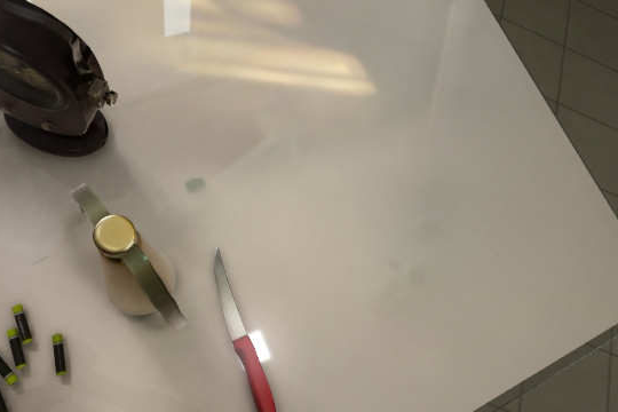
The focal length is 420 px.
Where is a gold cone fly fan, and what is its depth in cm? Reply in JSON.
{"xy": [117, 238], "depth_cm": 27.1}
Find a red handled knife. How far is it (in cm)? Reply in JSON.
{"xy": [226, 294], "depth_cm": 52.0}
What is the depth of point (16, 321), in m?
0.46
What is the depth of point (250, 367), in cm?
49.5
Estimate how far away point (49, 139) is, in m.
0.52
